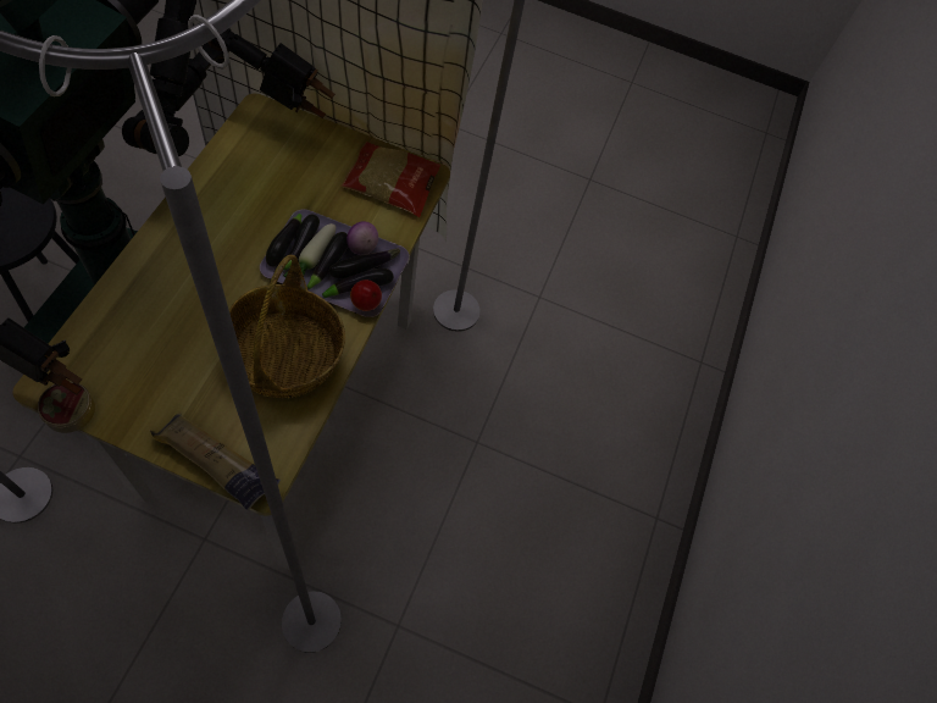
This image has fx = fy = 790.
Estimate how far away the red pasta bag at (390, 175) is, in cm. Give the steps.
True span ≈ 19.9 cm
Edge pixels: (356, 162), (429, 190)
Span in pixels = sqrt((429 - 356)^2 + (190 - 162)^2) = 78 px
Distance from the camera = focal length * true span / span in pixels = 790 * 19.9 / 78 = 201.6 cm
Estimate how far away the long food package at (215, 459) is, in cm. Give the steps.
True span ≈ 24.0 cm
Edge pixels: (168, 423), (262, 496)
Span in pixels = sqrt((262 - 168)^2 + (496 - 423)^2) = 119 px
Distance from the camera = focal length * true span / span in pixels = 790 * 24.0 / 119 = 159.3 cm
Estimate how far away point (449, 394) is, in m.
2.54
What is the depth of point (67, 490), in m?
2.25
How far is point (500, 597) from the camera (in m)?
2.25
